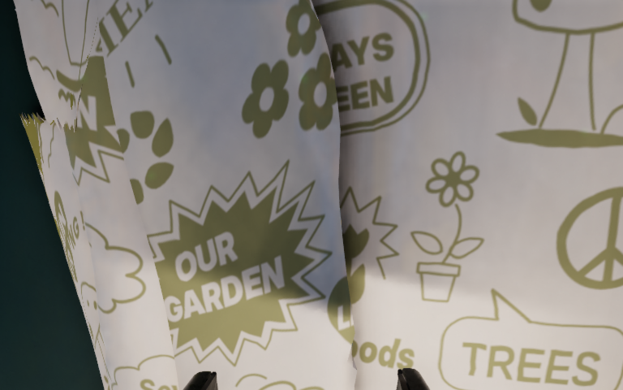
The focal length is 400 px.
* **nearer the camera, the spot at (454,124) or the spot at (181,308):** The spot at (454,124).
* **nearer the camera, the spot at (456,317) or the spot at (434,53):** The spot at (434,53).
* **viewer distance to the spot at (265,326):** 121 millimeters.
